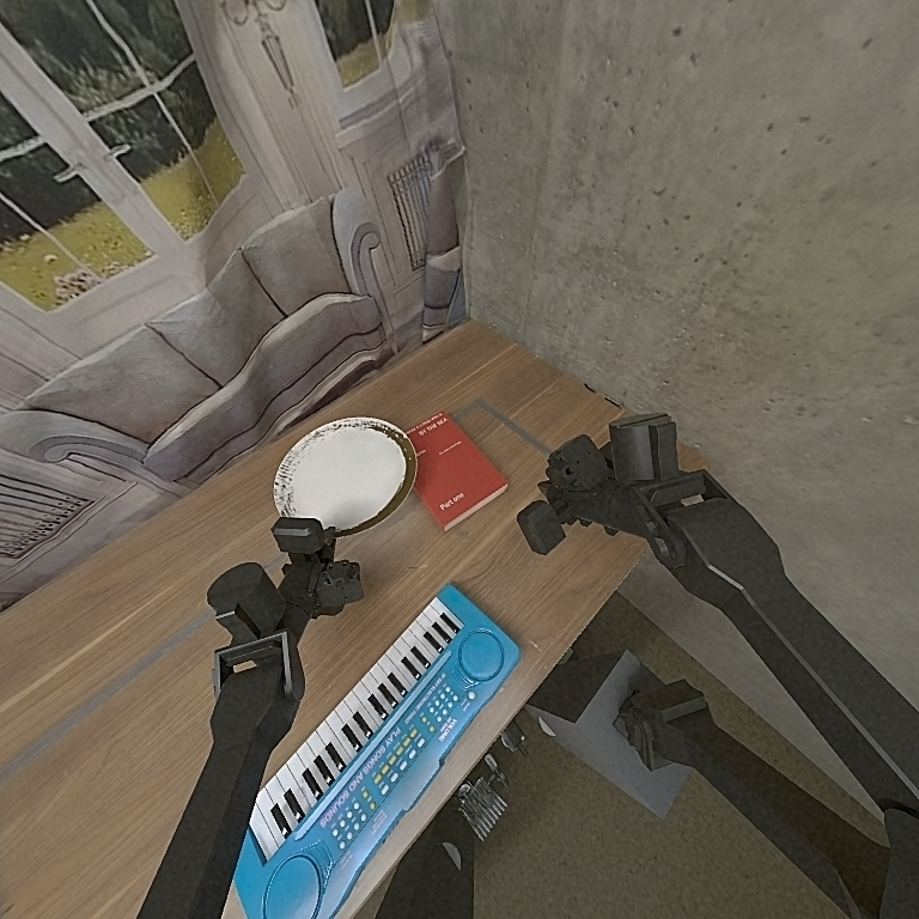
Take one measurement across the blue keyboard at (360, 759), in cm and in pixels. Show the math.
True span ≈ 16.9 cm
Edges: (317, 728), (418, 801)
Span in pixels = √((418 - 317)² + (801 - 728)²) = 125 px
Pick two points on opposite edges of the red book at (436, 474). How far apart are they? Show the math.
True span ≈ 16.2 cm
Edges: (414, 491), (476, 446)
Span in pixels = √((476 - 414)² + (491 - 446)²) = 77 px
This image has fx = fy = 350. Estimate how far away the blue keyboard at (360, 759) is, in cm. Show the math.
Depth = focal length × true span / span in pixels = 350 × 16.9 / 125 = 47.3 cm
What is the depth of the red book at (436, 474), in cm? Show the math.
Depth = focal length × true span / span in pixels = 350 × 16.2 / 77 = 73.6 cm
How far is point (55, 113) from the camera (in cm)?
36.1
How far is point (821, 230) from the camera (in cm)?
43.6
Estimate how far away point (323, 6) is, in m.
0.464
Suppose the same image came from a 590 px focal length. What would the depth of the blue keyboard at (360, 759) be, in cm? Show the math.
Depth = focal length × true span / span in pixels = 590 × 16.9 / 125 = 79.8 cm
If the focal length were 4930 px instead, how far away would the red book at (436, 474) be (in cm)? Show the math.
Depth = focal length × true span / span in pixels = 4930 × 16.2 / 77 = 1037.2 cm
